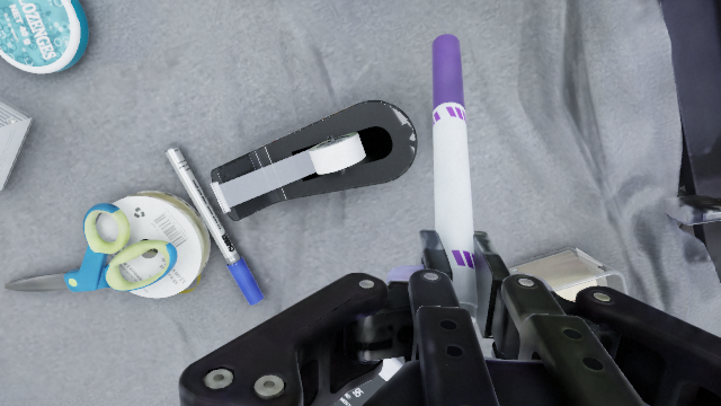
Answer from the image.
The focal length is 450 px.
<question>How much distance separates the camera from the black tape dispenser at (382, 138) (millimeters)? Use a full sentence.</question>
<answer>The black tape dispenser at (382, 138) sits 379 mm from the camera.</answer>
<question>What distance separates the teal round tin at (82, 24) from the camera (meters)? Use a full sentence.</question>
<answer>Measured from the camera, the teal round tin at (82, 24) is 0.36 m away.</answer>
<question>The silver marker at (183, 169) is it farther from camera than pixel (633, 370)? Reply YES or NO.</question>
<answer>YES</answer>
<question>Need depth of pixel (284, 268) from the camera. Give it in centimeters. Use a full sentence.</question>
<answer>Seen from the camera, pixel (284, 268) lies at a depth of 43 cm.</answer>
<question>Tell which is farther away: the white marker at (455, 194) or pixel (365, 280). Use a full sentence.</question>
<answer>From the camera's viewpoint, the farther of the white marker at (455, 194) and pixel (365, 280) is the white marker at (455, 194).</answer>
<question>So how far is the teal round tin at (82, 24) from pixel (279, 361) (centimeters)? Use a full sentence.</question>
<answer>Going straight from the teal round tin at (82, 24) to pixel (279, 361) covers 39 cm.</answer>
